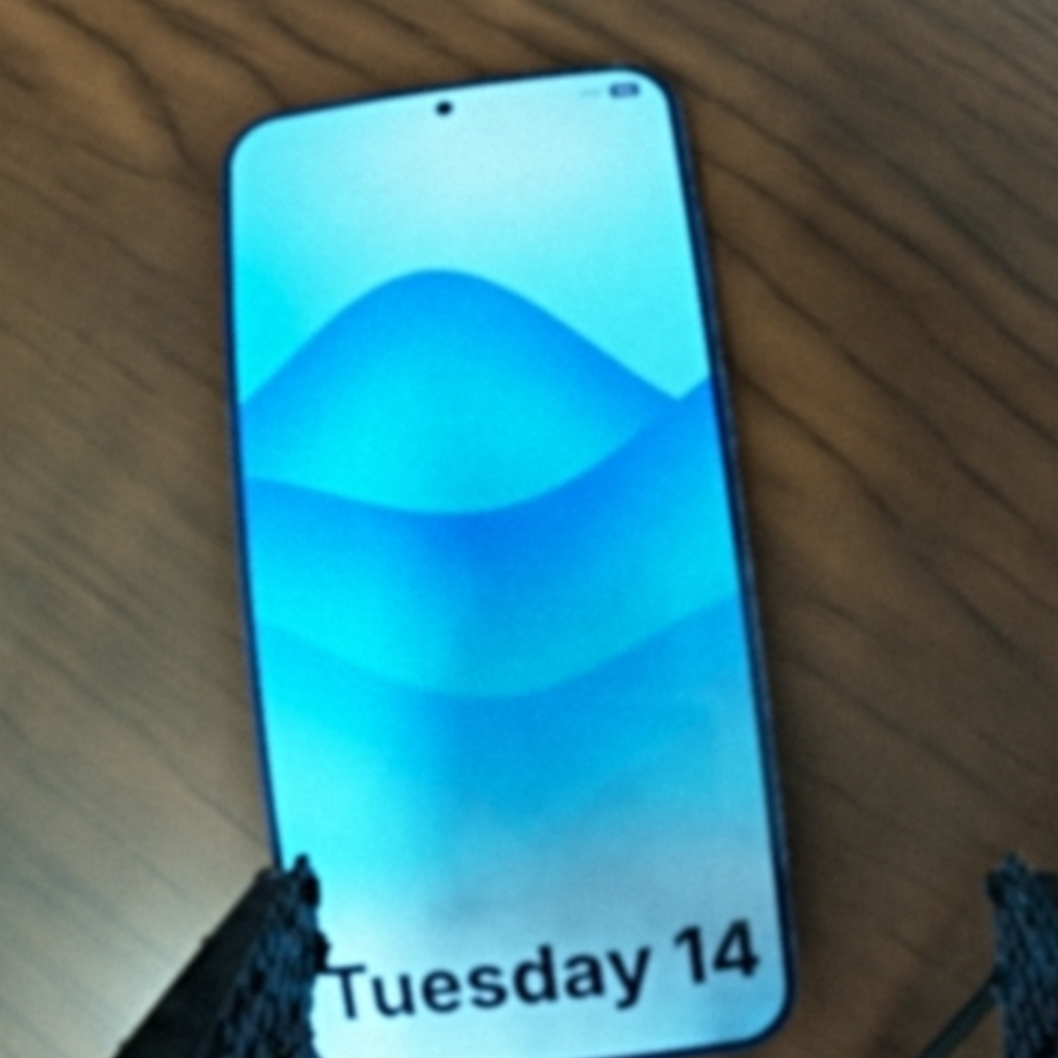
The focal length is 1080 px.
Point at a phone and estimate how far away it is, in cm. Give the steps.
Pixel: (488, 649)
Endpoints: (241, 610), (747, 548)
Size in pixels = sqrt((747 - 241)^2 + (610 - 548)^2) = 510 px
True size: about 7.5 cm
Distance from the camera = focal length * true size / size in pixels = 1080 * 7.5 / 510 = 15.9 cm
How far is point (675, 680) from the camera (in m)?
0.155
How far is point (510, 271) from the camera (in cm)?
15.6
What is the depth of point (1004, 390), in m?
0.166
